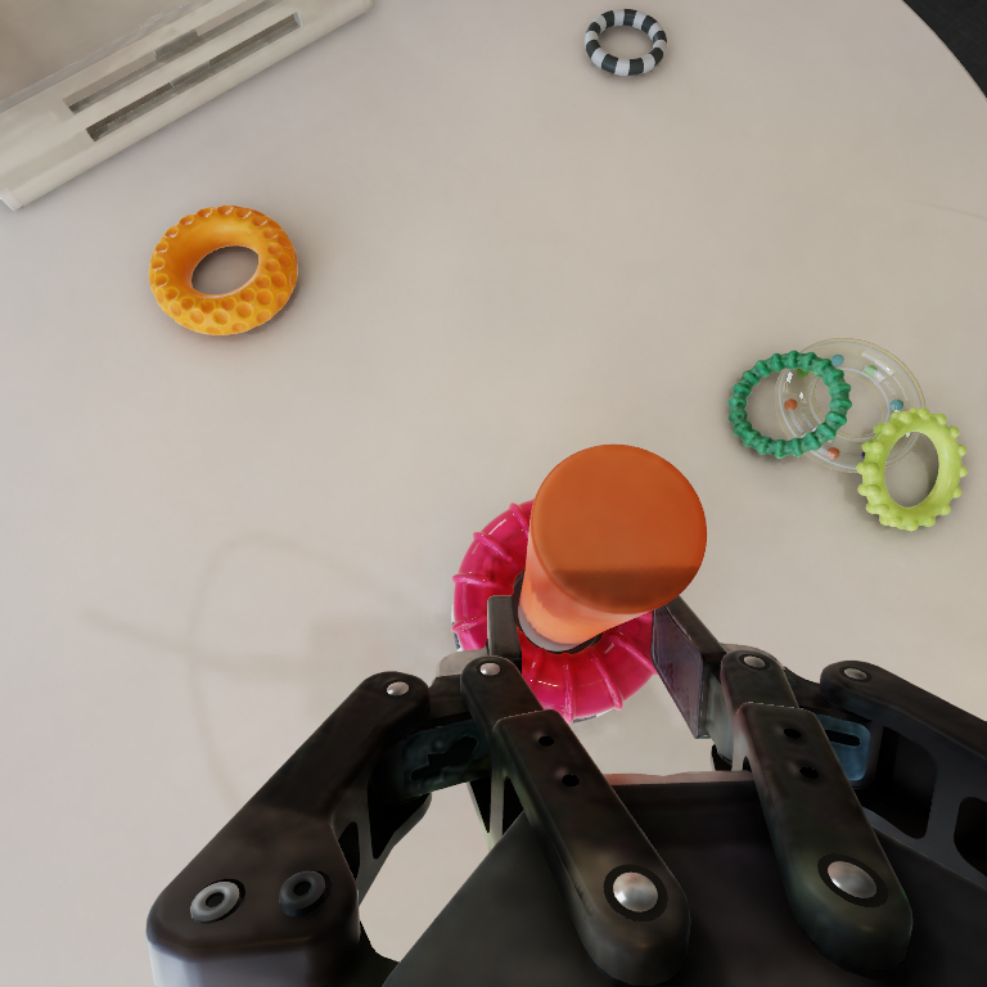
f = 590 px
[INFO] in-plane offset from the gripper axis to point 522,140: Right: 1 cm, then up: 22 cm
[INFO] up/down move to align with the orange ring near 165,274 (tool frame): Up: 12 cm
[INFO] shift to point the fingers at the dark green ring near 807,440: Right: 15 cm, then up: 3 cm
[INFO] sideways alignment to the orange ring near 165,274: Left: 21 cm
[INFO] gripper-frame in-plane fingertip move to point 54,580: Left: 26 cm, then down: 5 cm
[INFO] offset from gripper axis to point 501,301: Left: 1 cm, then up: 11 cm
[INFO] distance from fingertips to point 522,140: 38 cm
